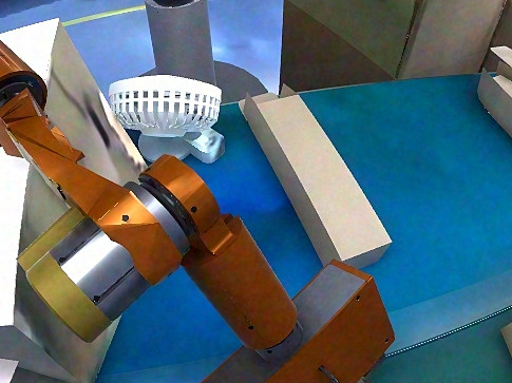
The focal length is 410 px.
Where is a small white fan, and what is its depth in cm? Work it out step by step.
Pixel: (162, 126)
Opposite edges: (117, 119), (217, 119)
Apparent span = 217 - 117 = 100 px
Physical span ≈ 12.3 cm
Distance from the camera = focal length * physical span / apparent span = 410 * 12.3 / 100 = 50.4 cm
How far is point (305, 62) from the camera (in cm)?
101.2
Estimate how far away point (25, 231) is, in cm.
27.0
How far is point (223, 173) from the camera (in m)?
0.56
